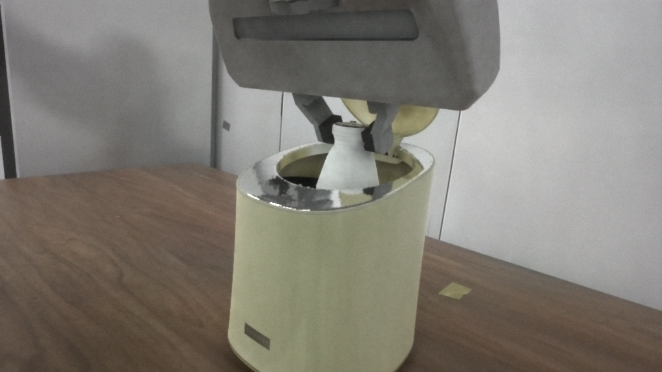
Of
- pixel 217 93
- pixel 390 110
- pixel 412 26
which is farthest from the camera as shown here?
pixel 217 93

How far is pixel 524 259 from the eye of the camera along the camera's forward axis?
60.4 cm

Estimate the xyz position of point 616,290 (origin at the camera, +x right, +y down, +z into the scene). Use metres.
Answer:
(0.377, 0.138, 0.526)

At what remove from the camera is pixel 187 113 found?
3.083ft

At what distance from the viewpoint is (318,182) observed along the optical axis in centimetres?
30.1

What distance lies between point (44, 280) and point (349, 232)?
0.327 m

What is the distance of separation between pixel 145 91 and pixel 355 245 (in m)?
0.782

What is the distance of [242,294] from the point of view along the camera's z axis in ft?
0.897

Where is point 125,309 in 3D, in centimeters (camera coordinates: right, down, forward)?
(-17.9, 10.7, 34.6)

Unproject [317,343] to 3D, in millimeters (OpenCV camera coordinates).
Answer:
(-8, 96, 243)

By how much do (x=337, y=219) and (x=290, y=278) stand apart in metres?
0.048

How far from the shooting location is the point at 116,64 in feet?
2.620

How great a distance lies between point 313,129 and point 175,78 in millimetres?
342

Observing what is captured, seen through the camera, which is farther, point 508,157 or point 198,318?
point 508,157

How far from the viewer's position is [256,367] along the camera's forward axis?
272mm

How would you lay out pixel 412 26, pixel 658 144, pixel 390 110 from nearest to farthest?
pixel 412 26 < pixel 390 110 < pixel 658 144

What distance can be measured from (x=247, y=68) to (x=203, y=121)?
73.1cm

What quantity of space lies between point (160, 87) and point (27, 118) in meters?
0.256

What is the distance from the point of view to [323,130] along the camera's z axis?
0.985ft

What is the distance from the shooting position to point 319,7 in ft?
0.704

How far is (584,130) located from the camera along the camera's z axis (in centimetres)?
53.2

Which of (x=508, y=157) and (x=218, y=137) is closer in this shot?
(x=508, y=157)

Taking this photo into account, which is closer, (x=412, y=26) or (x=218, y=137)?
(x=412, y=26)
